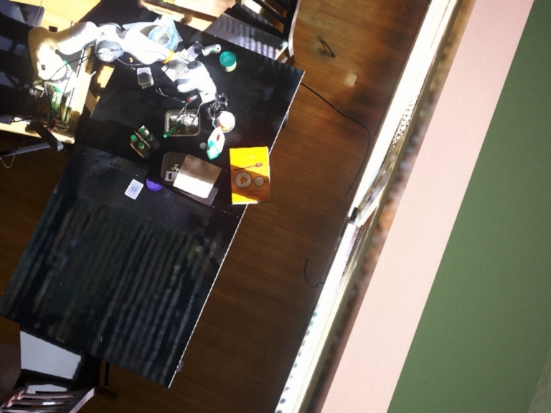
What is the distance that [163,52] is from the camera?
326.9 cm

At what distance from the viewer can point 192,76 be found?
3.27 m

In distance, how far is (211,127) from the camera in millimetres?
3606

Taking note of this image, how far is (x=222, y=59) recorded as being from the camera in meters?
3.61

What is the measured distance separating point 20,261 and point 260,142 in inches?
53.61

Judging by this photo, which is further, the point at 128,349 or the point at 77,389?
the point at 77,389

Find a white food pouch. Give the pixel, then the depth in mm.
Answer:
[214, 147], 3473 mm

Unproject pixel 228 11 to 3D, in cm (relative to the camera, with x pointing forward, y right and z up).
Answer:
(405.5, -27.8, 115.4)

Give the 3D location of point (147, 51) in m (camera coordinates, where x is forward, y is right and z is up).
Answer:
(3.136, -0.587, 0.712)

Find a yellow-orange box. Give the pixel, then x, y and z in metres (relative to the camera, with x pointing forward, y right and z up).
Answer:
(251, 185), at (3.495, -0.123, 0.108)

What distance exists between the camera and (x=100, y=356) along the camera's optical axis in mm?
3357

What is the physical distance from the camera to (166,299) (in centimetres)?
342.0

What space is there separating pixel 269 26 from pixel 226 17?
0.854ft

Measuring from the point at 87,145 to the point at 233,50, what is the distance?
36.52 inches

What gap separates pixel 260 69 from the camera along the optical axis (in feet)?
12.06

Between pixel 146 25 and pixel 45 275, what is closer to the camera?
pixel 45 275

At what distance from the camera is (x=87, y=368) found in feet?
11.88

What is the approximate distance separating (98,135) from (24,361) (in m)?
1.26
